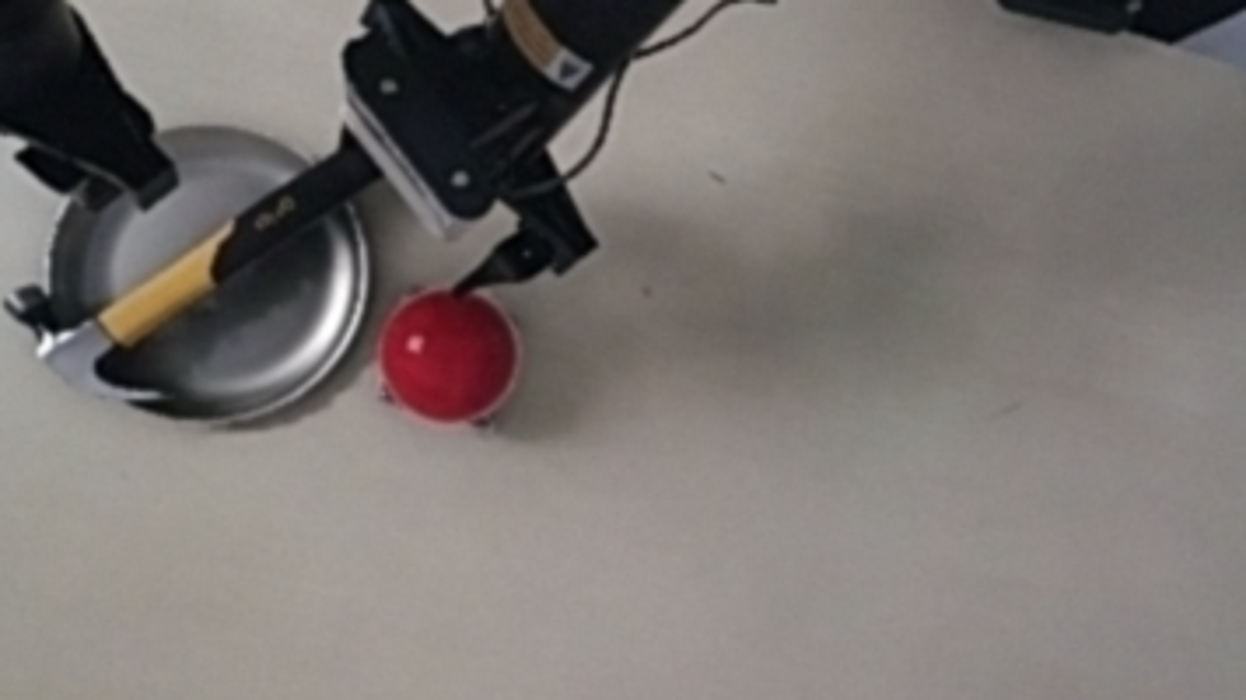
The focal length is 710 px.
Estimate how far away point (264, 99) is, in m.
0.503
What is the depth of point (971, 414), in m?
0.568
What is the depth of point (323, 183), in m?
0.467
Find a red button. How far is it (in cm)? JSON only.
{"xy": [449, 383], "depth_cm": 43.3}
